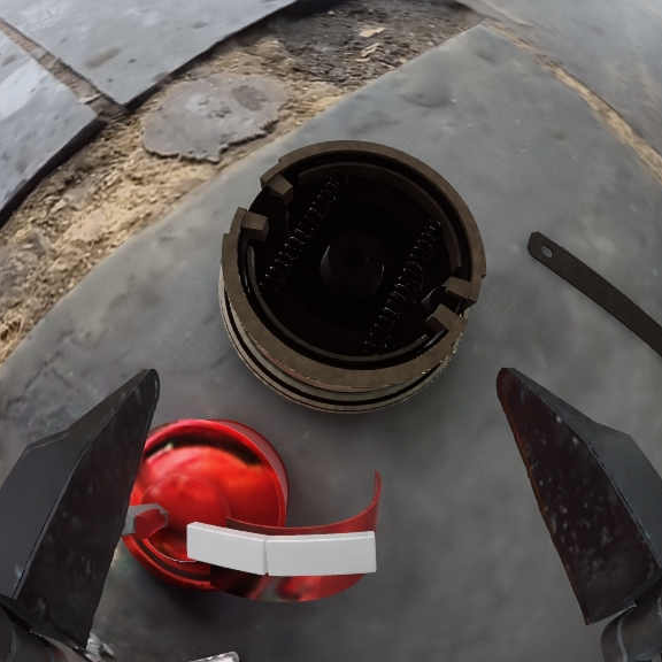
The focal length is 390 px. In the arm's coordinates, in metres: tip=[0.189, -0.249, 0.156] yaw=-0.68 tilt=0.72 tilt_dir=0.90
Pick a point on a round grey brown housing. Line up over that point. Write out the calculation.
Round grey brown housing: pixel (379, 233)
Spot straight below the gripper: (316, 391)
Gap right in the image: about 0.039 m
Gap up in the image: about 0.093 m
Image right, in the arm's axes = (cos(yaw), sin(yaw)) = (cos(-0.68), sin(-0.68)) = (0.778, -0.629)
Image up, in the arm's axes = (-sin(yaw), cos(yaw)) = (0.629, 0.778)
Move = gap right * image right + gap up * image up = 0.039 * (0.778, -0.629) + 0.093 * (0.629, 0.778) = (0.089, 0.048) m
Target = tip + move = (0.189, -0.249) + (0.089, 0.048) = (0.278, -0.201) m
Distance to move = sqrt(0.089^2 + 0.048^2) = 0.101 m
Already lined up (within 0.02 m)? 0.101 >= 0.02, so no
